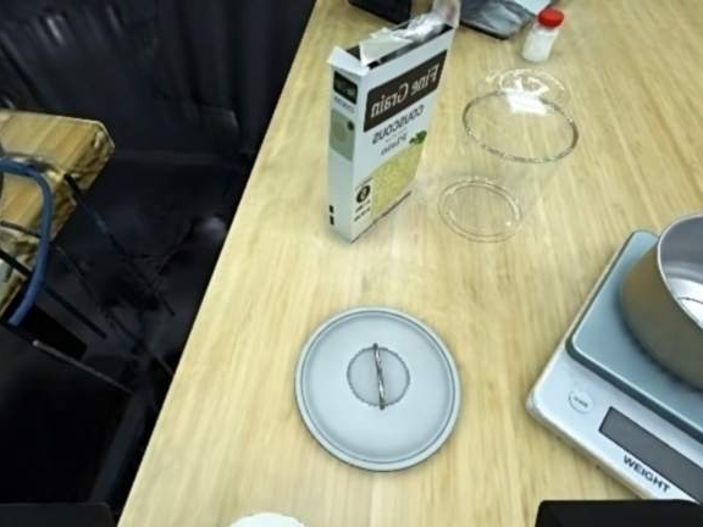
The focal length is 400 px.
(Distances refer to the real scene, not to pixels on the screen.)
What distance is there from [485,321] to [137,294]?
117.3 cm

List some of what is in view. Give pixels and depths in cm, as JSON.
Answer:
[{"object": "clear drinking glass", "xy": [494, 132], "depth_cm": 37.3}, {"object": "small white bottle", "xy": [530, 53], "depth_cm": 55.4}, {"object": "grey lid", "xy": [375, 367], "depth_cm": 29.7}]

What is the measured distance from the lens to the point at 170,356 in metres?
1.103

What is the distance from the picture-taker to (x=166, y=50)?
119.6cm

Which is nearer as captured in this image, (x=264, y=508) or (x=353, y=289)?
(x=264, y=508)

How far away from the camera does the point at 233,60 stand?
46.79 inches

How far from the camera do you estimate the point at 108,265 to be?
4.144ft

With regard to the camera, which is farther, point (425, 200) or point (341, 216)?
point (425, 200)

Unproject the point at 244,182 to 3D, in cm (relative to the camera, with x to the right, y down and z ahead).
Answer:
(-41.2, -31.1, 150.4)

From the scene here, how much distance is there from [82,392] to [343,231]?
105.3 cm

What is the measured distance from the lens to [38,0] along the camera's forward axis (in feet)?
3.551

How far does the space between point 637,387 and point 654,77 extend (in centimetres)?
47.5

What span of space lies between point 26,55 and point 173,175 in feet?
1.852

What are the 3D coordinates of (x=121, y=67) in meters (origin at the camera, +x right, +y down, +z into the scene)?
(-0.744, -0.632, 1.246)

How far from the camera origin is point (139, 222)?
4.492ft

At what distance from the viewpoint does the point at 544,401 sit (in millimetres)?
280

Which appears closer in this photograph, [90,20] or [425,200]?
[425,200]

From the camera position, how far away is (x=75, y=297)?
1.192m
